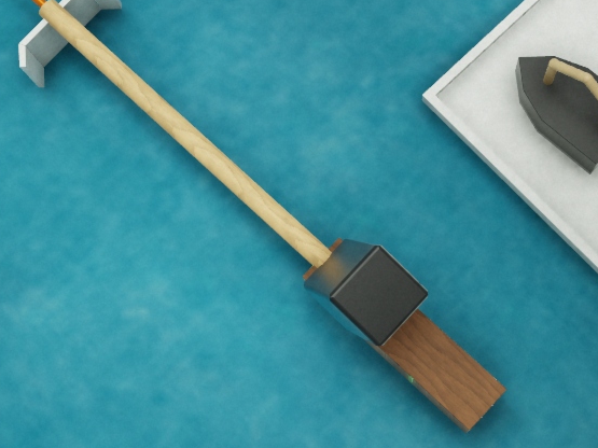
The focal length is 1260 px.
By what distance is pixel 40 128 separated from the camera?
22.17 inches

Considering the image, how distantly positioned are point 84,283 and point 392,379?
0.458ft

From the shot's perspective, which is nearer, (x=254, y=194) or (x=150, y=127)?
(x=254, y=194)

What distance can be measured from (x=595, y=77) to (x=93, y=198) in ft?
0.728

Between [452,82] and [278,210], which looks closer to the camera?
[278,210]

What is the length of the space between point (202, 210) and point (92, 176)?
5.2 centimetres

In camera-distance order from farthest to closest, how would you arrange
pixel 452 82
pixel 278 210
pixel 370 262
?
pixel 452 82
pixel 278 210
pixel 370 262

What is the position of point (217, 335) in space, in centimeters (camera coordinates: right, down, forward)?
(-3.5, 4.8, 53.8)

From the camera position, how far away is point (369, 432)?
524 millimetres

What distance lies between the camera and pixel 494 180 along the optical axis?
54.2cm

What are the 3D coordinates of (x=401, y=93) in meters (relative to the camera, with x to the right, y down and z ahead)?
(0.045, -0.058, 0.553)

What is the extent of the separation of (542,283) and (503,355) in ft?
0.114

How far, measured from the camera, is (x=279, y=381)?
0.532 m

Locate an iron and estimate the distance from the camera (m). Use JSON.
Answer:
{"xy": [564, 98], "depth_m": 0.523}

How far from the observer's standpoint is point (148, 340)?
540 millimetres

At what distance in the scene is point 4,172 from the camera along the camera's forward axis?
1.838 feet

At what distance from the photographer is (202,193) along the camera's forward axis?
0.551 metres

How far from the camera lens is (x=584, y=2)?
0.550 m
